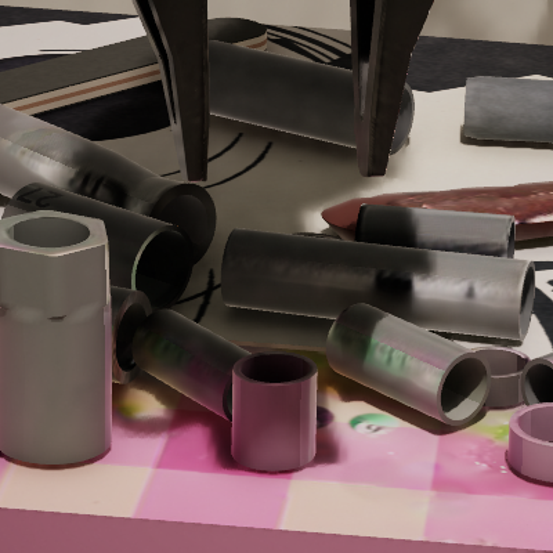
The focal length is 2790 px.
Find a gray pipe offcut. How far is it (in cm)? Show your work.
Position in the image: (394, 351)
Opposite edges: (331, 327), (486, 399)
Size in the image = √((486 − 331)² + (399 − 327)²) = 171 px
True size ≈ 4.9 cm
Distance from the camera = focal length × true size / size in the image = 2790 × 4.9 / 171 = 79.9 cm
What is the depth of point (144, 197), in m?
0.862
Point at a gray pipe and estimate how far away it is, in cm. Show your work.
Position in the image: (380, 275)
Opposite edges: (221, 266), (533, 301)
Size in the image = √((533 − 221)² + (301 − 266)²) = 314 px
True size ≈ 9.4 cm
Distance from the camera = focal length × true size / size in the image = 2790 × 9.4 / 314 = 83.5 cm
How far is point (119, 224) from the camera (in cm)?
83.4
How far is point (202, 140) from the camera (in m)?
0.712
